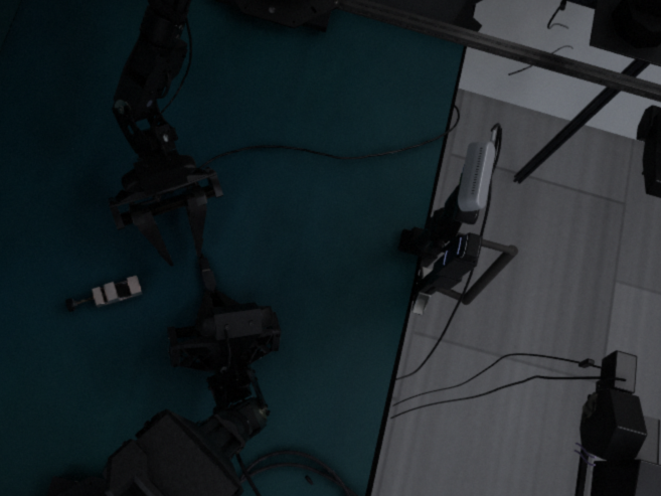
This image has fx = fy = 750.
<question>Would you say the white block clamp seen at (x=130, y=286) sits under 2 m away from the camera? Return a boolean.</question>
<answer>true</answer>
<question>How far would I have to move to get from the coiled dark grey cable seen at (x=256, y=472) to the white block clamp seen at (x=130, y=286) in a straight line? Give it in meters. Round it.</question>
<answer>around 0.31 m</answer>
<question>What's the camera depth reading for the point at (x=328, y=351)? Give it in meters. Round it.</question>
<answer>around 1.10 m</answer>
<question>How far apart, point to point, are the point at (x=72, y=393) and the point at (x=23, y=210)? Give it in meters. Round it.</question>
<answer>around 0.28 m</answer>
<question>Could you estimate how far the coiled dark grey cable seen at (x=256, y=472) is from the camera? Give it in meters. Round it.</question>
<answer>around 1.03 m</answer>
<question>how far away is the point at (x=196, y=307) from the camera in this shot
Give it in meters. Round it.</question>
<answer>around 1.09 m</answer>
